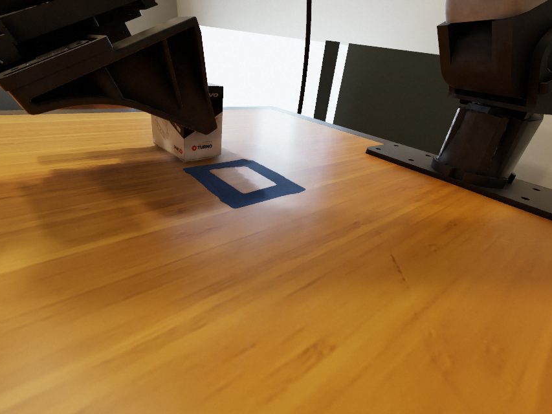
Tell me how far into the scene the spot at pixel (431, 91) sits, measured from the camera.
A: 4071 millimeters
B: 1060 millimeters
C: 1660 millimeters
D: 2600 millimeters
B: 1060 millimeters

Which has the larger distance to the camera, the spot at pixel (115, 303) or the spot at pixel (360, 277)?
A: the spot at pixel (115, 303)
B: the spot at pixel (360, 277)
B: the spot at pixel (360, 277)

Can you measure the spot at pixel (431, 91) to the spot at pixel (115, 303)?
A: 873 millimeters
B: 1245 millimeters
B: 1245 millimeters

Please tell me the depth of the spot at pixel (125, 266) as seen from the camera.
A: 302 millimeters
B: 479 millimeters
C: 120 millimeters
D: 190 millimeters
C: 120 millimeters

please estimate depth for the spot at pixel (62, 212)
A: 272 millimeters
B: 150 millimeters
B: 150 millimeters

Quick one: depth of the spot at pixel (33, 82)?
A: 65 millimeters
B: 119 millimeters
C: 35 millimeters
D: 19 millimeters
B: 119 millimeters

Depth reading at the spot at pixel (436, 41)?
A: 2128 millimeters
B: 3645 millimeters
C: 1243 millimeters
C: 1243 millimeters

